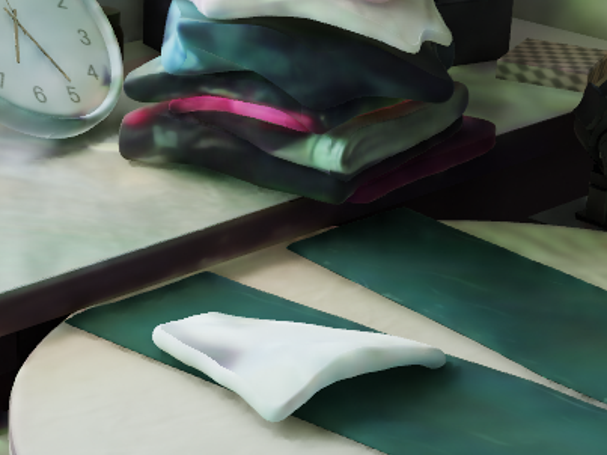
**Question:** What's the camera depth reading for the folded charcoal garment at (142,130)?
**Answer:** 2.25 m.

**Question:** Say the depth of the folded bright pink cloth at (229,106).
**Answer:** 2.16 m.

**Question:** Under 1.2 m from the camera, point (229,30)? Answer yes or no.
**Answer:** No.

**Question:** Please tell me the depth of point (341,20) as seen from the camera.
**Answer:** 2.09 m.

